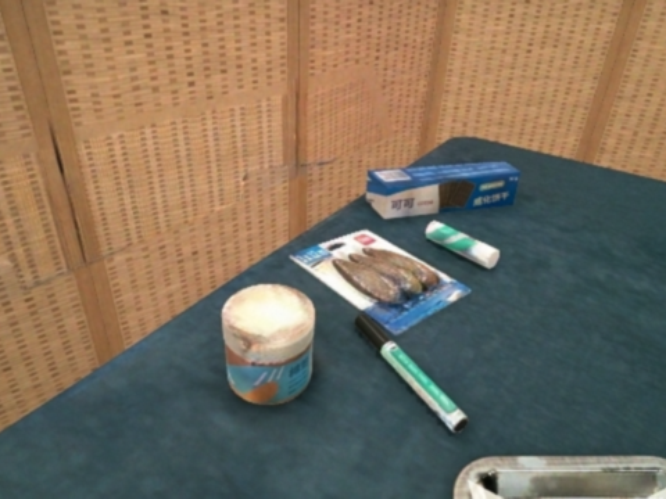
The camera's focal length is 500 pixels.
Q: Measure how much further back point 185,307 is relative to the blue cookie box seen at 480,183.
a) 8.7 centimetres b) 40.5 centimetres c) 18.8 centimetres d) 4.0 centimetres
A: b)
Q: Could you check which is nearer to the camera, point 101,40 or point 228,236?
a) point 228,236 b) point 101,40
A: b)
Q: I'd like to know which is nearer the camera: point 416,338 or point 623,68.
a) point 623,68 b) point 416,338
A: b)
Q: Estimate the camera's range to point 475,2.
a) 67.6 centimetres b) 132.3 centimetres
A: b)
